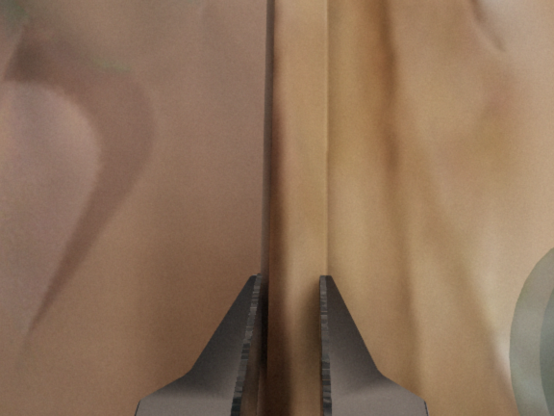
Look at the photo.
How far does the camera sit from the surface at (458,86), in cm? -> 12.9 cm.
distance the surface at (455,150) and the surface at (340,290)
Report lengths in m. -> 0.045 m.
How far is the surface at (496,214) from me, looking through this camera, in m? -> 0.127 m.
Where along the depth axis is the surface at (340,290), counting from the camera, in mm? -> 110 mm.
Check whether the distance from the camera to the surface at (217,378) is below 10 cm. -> Yes.
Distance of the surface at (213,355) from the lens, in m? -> 0.079 m.
